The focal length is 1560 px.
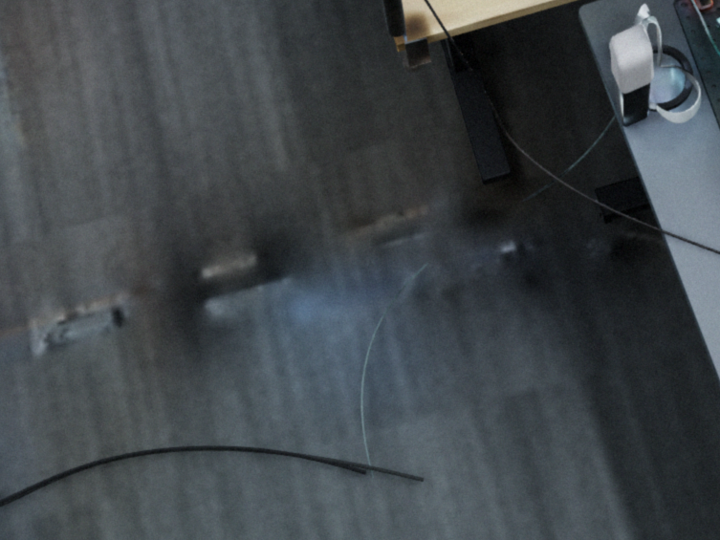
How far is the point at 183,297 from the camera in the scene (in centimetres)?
327.4

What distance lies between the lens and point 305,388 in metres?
3.169

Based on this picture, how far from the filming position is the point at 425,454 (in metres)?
3.087

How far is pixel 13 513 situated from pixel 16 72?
0.995 metres

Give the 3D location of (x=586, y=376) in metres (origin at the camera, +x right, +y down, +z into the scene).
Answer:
(0.450, 0.211, 3.087)

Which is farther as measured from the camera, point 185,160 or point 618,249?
point 185,160

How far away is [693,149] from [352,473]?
3.448 feet

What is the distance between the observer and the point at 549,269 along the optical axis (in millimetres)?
3170

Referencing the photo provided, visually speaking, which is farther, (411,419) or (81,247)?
(81,247)

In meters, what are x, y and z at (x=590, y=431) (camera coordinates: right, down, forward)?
(0.452, 0.317, 3.051)

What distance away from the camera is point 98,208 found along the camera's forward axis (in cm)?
337.0

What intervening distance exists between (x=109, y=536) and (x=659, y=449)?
1.104 m

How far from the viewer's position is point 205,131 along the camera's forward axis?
3390mm

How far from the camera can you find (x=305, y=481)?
3107 millimetres

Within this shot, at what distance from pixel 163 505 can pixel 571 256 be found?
3.165 feet

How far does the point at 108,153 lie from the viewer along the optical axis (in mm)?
3409
